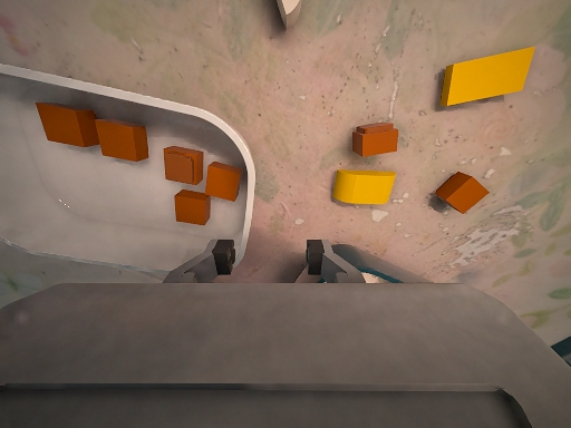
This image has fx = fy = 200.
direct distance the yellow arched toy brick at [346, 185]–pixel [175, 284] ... 18 centimeters
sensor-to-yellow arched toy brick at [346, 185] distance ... 21 centimeters
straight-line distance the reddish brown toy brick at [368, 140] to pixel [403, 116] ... 6 centimeters
